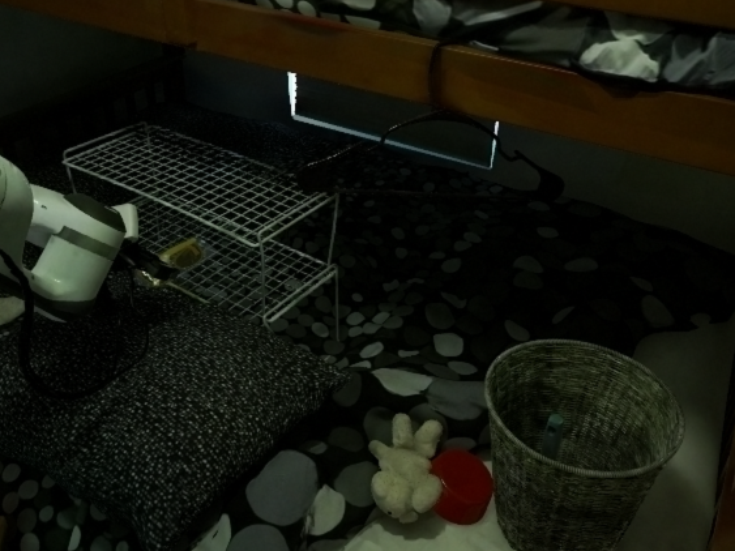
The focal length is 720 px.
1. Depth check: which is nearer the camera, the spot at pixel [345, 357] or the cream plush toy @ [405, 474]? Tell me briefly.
The cream plush toy @ [405, 474] is nearer the lens.
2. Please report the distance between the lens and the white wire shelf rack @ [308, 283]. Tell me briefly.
Depth: 4.8 feet.
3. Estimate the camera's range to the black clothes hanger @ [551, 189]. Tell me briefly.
Somewhere near 3.7 feet.
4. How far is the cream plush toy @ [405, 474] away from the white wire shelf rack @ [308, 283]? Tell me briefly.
Estimated: 1.4 feet.
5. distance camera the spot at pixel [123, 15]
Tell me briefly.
It's 4.1 feet away.
